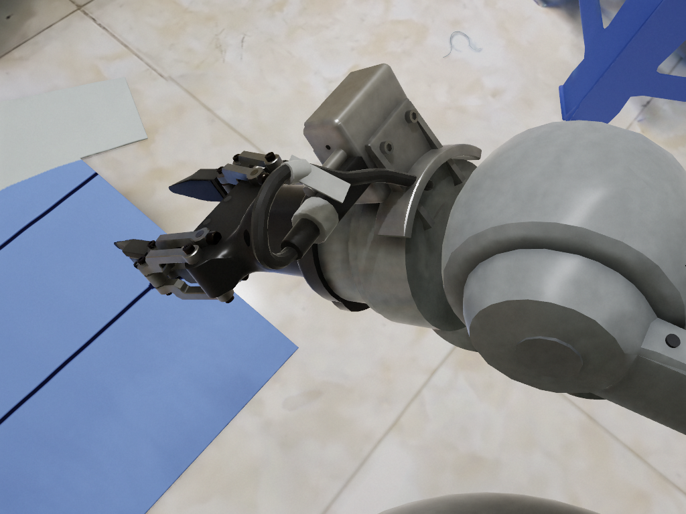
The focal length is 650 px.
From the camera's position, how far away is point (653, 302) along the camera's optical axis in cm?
21.0

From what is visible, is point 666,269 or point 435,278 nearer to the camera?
point 666,269

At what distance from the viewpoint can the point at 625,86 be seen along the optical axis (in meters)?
0.767

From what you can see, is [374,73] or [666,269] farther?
[374,73]

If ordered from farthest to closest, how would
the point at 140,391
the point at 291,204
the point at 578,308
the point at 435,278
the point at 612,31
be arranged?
1. the point at 612,31
2. the point at 140,391
3. the point at 291,204
4. the point at 435,278
5. the point at 578,308

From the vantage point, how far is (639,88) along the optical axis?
0.769 metres

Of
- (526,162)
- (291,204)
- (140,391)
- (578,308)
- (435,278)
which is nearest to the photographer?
(578,308)

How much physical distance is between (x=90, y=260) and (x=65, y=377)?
0.118 metres

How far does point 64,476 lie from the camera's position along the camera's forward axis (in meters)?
0.563

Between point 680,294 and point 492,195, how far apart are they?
67 mm

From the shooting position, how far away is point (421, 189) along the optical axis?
0.255 meters

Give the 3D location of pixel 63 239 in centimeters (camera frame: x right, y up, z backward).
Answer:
(-28.1, 1.8, -65.4)

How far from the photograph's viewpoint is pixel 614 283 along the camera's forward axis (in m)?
0.204

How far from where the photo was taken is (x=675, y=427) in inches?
9.04

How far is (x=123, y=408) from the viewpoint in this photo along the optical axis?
1.949 feet

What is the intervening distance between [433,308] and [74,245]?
19.30 inches

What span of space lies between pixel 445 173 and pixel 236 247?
129 mm

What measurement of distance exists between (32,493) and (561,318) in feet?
1.689

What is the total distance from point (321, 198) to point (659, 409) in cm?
13.9

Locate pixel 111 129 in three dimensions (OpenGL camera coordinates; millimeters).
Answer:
(-255, 140, -716)

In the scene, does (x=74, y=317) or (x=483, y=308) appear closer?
(x=483, y=308)

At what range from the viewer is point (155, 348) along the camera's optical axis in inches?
24.48

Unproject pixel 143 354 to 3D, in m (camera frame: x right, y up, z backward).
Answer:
(-0.190, -0.092, -0.617)
